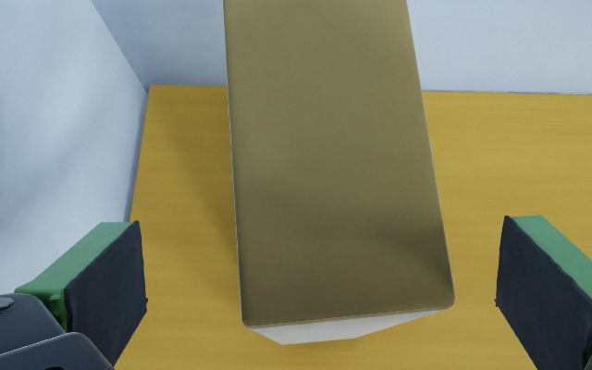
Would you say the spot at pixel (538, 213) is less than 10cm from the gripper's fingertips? Nope
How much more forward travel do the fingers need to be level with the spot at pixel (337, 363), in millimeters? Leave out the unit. 146
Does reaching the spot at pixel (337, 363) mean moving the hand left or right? right
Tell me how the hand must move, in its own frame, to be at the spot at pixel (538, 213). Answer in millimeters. right: 157 / down: 47 / forward: 194
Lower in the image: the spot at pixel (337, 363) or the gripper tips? The spot at pixel (337, 363)
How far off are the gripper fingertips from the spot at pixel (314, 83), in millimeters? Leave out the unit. 45
